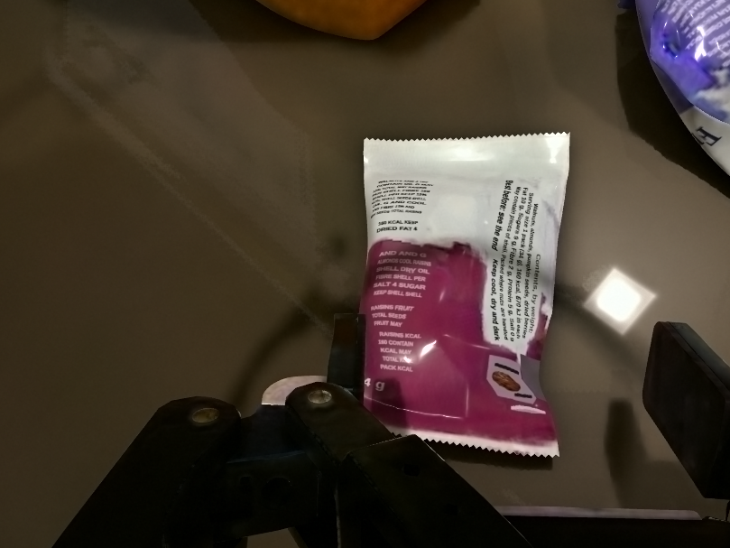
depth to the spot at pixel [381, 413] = 0.216 m.
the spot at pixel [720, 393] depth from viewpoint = 0.127 m.
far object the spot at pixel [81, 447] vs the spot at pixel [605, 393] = The spot at pixel [81, 447].
